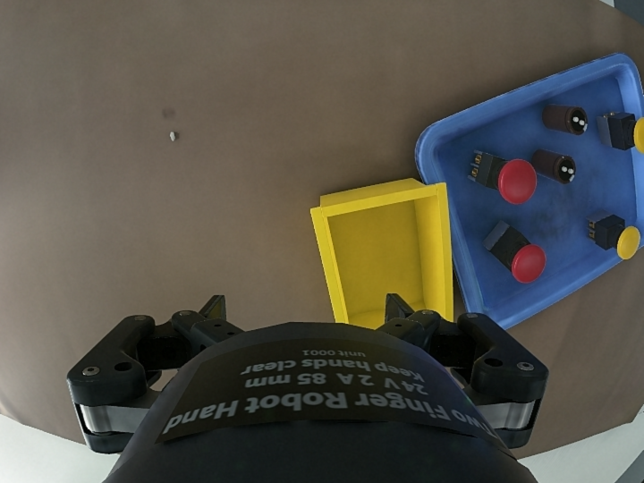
The horizontal offset in the image from the tool tip to the point at (172,126) is 5 in to the left.
The point at (449,180) lies roughly 9 in from the fingertips.
Centering the claw on the point at (477,309) means moving it 8 in to the right and 2 in down.
From the hand camera's perspective, the point at (172,126) is offset from the gripper centerline by 5 in up.
In camera coordinates, the point at (172,126) has a depth of 12 in.
In the gripper's forward direction, the gap from the tips to the point at (477,309) measures 6 in.
